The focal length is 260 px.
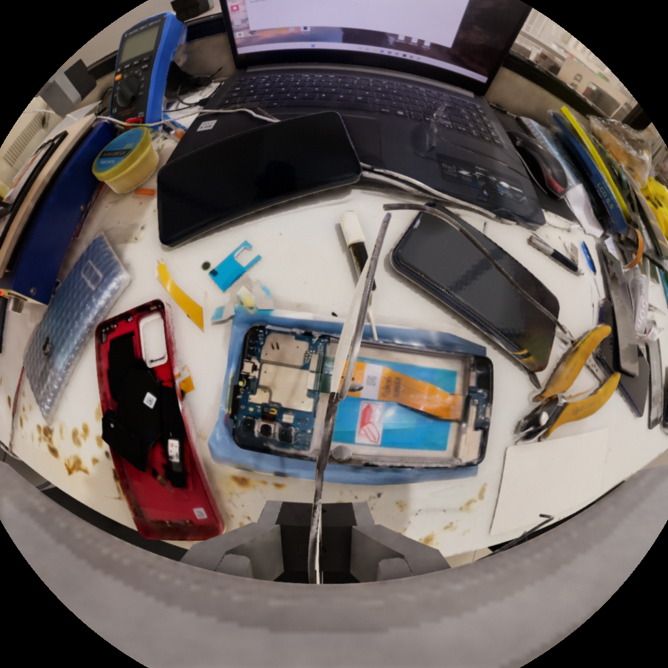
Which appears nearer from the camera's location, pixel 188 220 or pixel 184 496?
pixel 184 496

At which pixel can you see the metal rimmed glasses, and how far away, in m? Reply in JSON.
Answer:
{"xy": [346, 385], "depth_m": 0.057}

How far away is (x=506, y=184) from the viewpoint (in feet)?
0.596

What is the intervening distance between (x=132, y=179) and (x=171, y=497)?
0.274 meters

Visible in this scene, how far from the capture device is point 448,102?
0.212 meters

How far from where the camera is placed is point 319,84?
0.204 m

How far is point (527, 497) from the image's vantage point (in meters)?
0.138

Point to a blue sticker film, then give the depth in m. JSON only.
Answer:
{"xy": [219, 275], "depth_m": 0.162}

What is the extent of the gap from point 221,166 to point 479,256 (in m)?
0.203

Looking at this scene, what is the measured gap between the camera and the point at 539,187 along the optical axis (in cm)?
20.5

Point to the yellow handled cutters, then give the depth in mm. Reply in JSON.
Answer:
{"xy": [546, 414], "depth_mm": 145}

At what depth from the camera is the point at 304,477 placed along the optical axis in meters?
0.139

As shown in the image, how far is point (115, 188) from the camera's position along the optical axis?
0.169m

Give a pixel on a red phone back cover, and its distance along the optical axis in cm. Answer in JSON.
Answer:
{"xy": [179, 511], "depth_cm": 12.7}

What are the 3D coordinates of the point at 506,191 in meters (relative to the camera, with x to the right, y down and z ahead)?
(0.157, -0.130, 0.179)

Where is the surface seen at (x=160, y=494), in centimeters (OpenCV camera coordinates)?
(-11.9, 10.9, 12.9)

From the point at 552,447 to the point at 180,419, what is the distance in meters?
0.273

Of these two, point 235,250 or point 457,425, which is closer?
point 457,425

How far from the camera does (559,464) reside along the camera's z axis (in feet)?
0.470

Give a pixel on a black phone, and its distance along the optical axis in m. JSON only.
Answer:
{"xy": [223, 168], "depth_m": 0.159}

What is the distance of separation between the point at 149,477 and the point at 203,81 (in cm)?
46.0
